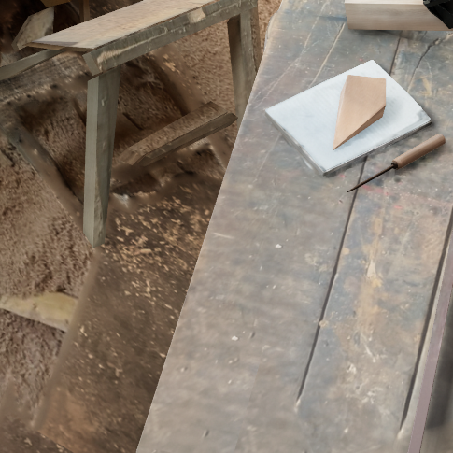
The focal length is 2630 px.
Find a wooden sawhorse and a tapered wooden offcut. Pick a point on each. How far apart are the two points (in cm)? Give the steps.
Wooden sawhorse: at (163, 139), depth ≈ 496.5 cm
Tapered wooden offcut: at (358, 96), depth ≈ 444.4 cm
Gap in the image plane ≈ 39.5 cm
Depth gap = 496.5 - 444.4 = 52.1 cm
Straight-line distance = √(gap in the image plane² + depth gap²) = √(39.5² + 52.1²) = 65.4 cm
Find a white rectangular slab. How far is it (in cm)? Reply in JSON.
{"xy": [314, 135], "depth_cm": 440.0}
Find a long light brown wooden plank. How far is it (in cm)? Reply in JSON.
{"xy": [372, 13], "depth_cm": 457.5}
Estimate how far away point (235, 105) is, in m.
5.096
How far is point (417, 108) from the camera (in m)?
4.481
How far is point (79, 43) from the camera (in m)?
4.685
